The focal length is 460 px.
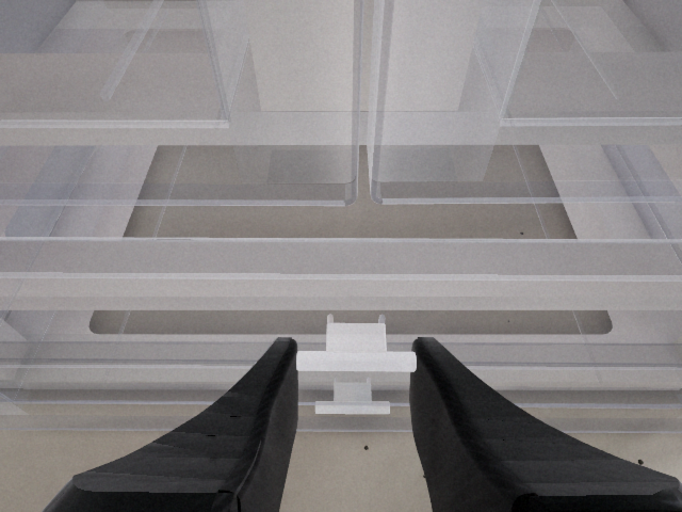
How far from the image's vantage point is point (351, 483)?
19.4 cm

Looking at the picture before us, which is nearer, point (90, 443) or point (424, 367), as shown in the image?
point (424, 367)

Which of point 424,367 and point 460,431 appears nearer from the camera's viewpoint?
point 460,431

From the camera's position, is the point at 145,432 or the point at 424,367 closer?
the point at 424,367

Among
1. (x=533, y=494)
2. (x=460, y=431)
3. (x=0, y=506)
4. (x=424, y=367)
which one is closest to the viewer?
(x=533, y=494)

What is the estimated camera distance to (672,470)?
197 mm

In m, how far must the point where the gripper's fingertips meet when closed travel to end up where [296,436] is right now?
0.10

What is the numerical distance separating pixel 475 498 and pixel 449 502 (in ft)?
0.06

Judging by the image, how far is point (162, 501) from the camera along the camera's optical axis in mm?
50

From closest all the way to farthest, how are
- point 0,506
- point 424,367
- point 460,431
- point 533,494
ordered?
point 533,494
point 460,431
point 424,367
point 0,506

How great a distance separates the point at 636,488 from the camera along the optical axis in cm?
5.3

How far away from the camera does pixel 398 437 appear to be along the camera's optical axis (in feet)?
0.68

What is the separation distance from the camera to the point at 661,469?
0.646 ft

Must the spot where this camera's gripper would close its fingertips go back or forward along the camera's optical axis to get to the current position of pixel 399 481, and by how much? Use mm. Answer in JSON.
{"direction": "forward", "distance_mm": 73}

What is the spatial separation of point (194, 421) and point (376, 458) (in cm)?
14.5

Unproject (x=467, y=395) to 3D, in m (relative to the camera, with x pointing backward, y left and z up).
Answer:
(-0.087, -0.024, -0.026)

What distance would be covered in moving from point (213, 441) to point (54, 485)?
17.6cm

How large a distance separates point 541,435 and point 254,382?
5.3cm

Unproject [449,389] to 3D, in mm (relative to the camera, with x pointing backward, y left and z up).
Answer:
(-89, -21, -26)

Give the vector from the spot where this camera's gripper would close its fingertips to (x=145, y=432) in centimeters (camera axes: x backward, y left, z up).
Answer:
(-8.6, 9.3, -5.0)

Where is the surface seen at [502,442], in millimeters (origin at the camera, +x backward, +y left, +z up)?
(-69, -24, -28)

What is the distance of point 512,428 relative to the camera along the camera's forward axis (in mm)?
74

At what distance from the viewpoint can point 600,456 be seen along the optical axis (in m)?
0.06

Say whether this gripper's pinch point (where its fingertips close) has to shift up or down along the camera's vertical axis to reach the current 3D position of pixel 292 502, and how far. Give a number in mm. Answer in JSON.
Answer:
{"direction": "down", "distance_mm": 73}

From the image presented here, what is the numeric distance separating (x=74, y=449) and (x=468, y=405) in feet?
0.64

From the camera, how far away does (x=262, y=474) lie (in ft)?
0.23
